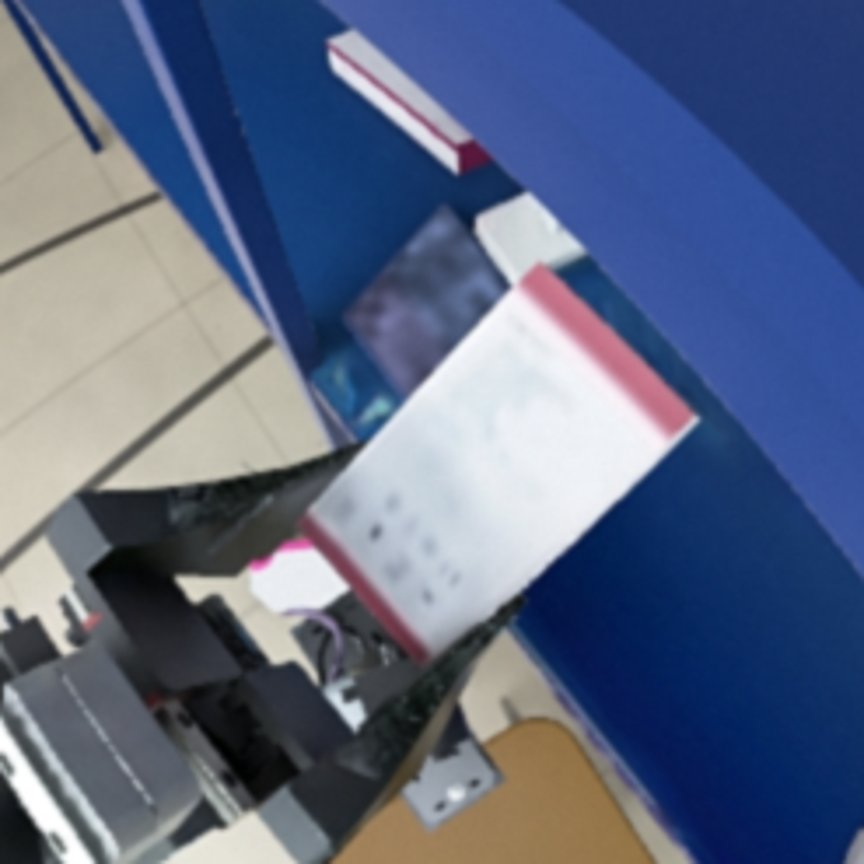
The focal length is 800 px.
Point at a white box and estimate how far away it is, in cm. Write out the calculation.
Location: (449, 529)
Edge pixels: (360, 599), (622, 337)
Span in pixels = √((622 − 360)² + (599 − 337)²) = 371 px
Actual span ≈ 12.2 cm
Depth = focal length × actual span / span in pixels = 800 × 12.2 / 371 = 26.3 cm
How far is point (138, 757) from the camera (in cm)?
14.4
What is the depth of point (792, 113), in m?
0.087
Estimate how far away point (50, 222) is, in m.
1.607
